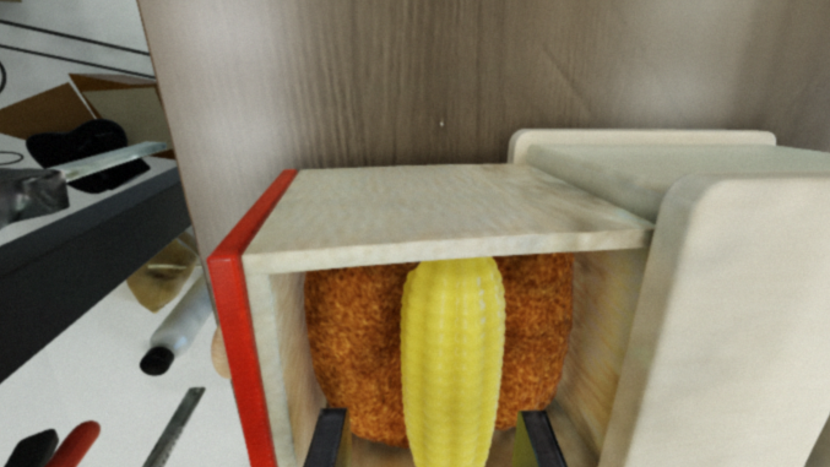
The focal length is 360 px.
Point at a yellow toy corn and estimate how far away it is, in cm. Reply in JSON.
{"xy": [446, 421], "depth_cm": 11.0}
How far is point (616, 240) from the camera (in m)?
0.095
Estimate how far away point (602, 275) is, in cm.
13.3
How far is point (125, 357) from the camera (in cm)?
94.2
